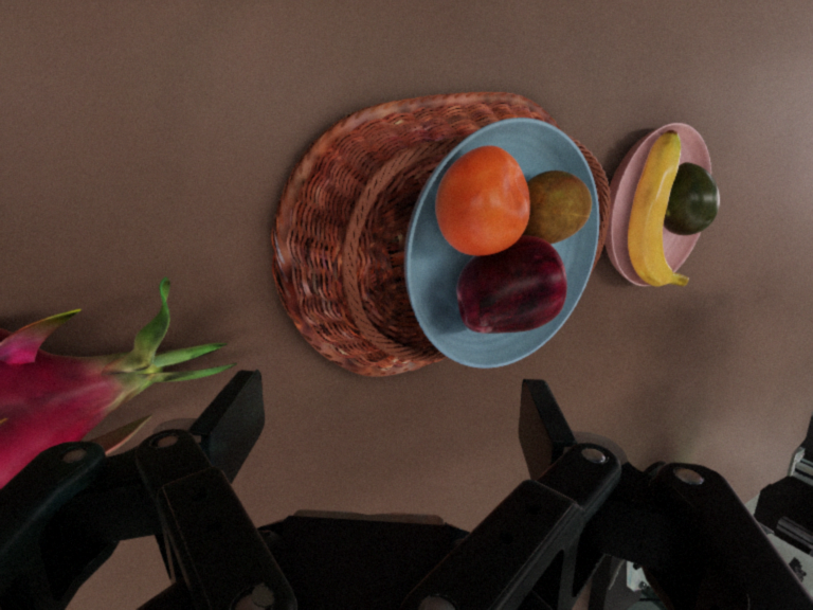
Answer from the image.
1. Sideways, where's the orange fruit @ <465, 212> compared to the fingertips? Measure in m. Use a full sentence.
The left/right displacement of the orange fruit @ <465, 212> relative to the tool tip is 0.036m to the right.
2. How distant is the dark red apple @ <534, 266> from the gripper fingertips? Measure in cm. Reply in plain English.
Straight-line range from the fingertips to the dark red apple @ <534, 266>: 19.9cm.
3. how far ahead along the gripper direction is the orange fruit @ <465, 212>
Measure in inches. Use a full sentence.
The remaining forward travel before the fingers are even with the orange fruit @ <465, 212> is 6.5in.
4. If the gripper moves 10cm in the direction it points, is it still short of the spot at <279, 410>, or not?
yep
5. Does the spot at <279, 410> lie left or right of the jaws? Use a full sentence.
To bring the tool in line with the spot at <279, 410>, nudge it left.
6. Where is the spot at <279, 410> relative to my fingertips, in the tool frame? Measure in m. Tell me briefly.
Move the gripper 0.117m to the left, 0.140m down and 0.216m forward.
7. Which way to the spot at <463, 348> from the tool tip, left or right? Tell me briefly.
Measured against the claw, the spot at <463, 348> lies right.
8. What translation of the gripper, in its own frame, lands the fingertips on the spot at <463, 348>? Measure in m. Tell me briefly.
Shift 0.044m to the right, 0.079m down and 0.217m forward.
